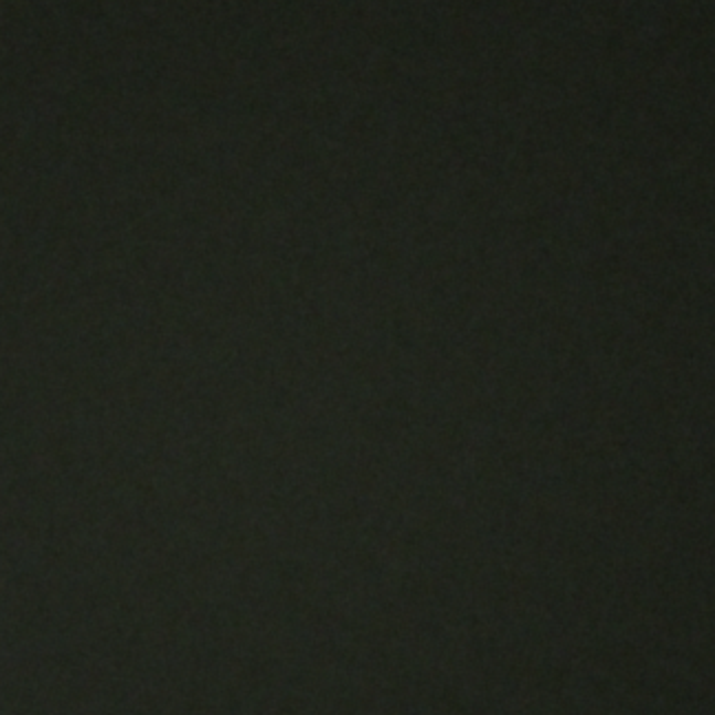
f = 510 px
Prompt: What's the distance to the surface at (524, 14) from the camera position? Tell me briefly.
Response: Somewhere near 35.1 inches.

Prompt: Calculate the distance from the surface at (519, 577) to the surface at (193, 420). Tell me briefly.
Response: Estimated: 27.8 inches.

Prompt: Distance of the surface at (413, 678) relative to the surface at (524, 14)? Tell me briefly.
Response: Roughly 41.2 inches in a straight line.

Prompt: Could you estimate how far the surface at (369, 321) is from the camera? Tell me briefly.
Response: Its depth is about 37.8 inches.

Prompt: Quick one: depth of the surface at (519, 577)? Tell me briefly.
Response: Around 34.3 inches.

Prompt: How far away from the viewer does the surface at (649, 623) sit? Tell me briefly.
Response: It's about 32.1 inches away.

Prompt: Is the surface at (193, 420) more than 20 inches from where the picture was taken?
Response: Yes

